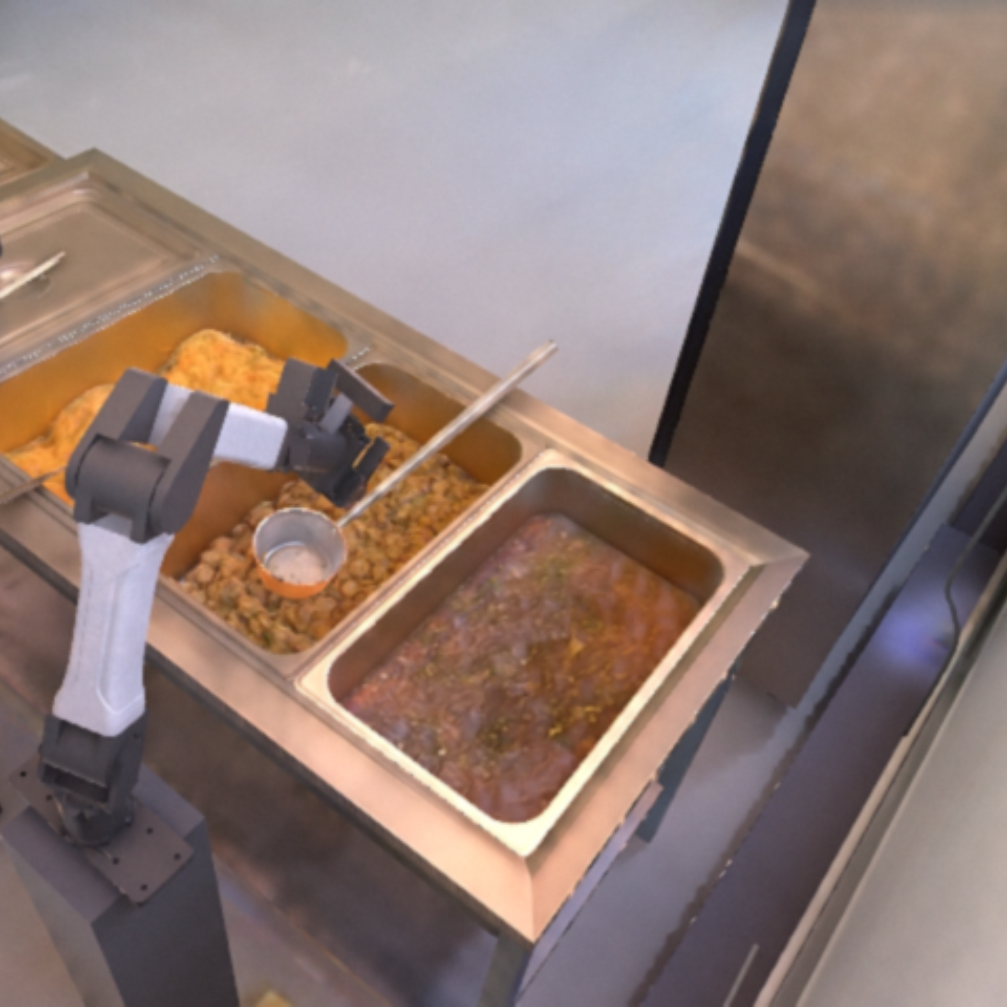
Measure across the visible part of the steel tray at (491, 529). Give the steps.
True size ≈ 32.6 cm
Opposite edges: (431, 556), (637, 713)
Apparent size = sqrt((637 - 431)^2 + (713 - 556)^2) = 259 px
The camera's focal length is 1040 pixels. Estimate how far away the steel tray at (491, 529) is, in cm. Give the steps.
Distance = focal length * true size / apparent size = 1040 * 32.6 / 259 = 130.9 cm
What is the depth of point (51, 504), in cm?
132.0
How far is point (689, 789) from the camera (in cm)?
202.3
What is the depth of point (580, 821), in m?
1.097
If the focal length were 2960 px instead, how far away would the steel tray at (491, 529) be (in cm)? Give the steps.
Distance = focal length * true size / apparent size = 2960 * 32.6 / 259 = 372.6 cm
